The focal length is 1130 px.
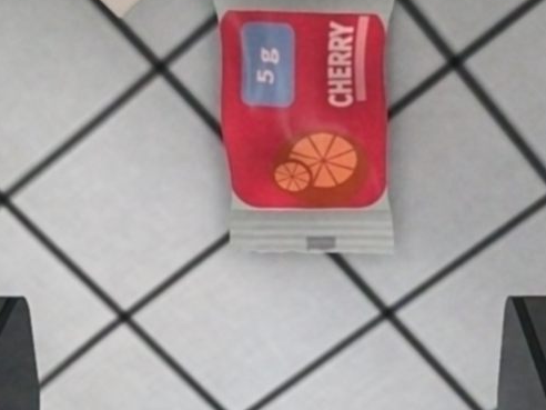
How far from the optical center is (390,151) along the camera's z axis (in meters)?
0.242

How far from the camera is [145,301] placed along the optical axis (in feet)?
0.854

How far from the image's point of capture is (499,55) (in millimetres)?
233

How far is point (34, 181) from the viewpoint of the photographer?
250mm

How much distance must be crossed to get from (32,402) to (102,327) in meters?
0.103

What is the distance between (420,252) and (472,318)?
21 millimetres

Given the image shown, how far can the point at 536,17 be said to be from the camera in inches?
9.02

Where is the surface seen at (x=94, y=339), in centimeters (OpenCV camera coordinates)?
(-4.2, 3.1, 26.5)

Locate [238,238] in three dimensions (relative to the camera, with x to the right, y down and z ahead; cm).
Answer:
(-0.8, 0.7, 24.8)

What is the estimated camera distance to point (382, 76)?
231mm

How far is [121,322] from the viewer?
0.862ft

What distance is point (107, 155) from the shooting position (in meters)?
0.246
